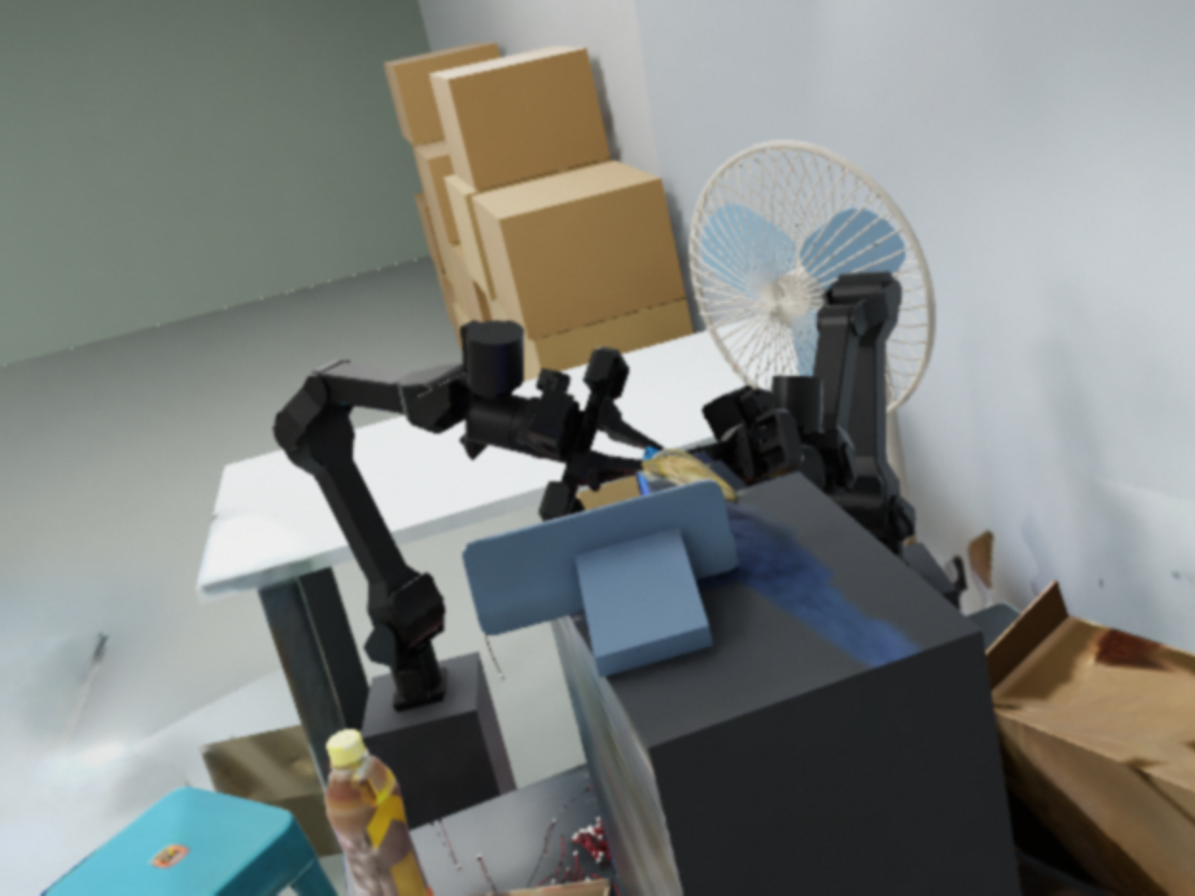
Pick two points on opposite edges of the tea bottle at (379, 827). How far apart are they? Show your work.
True span ≈ 5.8 cm
Opposite edges: (339, 841), (406, 819)
Span in the image = √((406 − 339)² + (841 − 819)²) = 71 px
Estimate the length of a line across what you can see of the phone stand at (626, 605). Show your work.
True span ≈ 7.6 cm
Opposite edges: (587, 616), (695, 587)
Span in the image = √((695 − 587)² + (616 − 587)²) = 112 px
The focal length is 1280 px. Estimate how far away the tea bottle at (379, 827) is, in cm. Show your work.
Depth = focal length × true span / span in the image = 1280 × 5.8 / 71 = 104.6 cm
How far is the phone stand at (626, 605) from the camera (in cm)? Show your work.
Depth = focal length × true span / span in the image = 1280 × 7.6 / 112 = 86.9 cm
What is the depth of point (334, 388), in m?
1.434
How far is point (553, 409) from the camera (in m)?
1.231
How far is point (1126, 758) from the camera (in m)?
1.002
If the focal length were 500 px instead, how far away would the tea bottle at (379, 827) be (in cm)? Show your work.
Depth = focal length × true span / span in the image = 500 × 5.8 / 71 = 40.8 cm
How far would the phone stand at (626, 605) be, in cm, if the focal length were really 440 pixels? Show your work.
Depth = focal length × true span / span in the image = 440 × 7.6 / 112 = 29.9 cm
